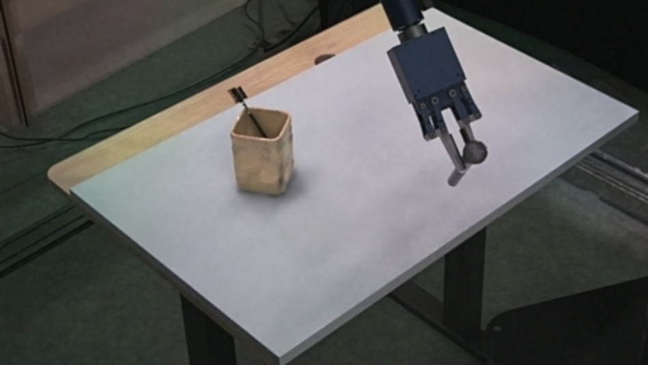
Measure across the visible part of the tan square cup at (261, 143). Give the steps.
True span: about 13.3 cm
Opposite edges: (260, 107), (264, 192)
Apparent span = sqrt((264 - 260)^2 + (192 - 107)^2) = 85 px
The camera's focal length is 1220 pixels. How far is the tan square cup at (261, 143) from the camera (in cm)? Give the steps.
Depth = focal length * true span / apparent span = 1220 * 13.3 / 85 = 190.9 cm
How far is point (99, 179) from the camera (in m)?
1.931
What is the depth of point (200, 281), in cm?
174.8
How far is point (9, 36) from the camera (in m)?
3.027
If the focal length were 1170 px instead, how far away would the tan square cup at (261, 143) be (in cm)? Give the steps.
Depth = focal length * true span / apparent span = 1170 * 13.3 / 85 = 183.1 cm
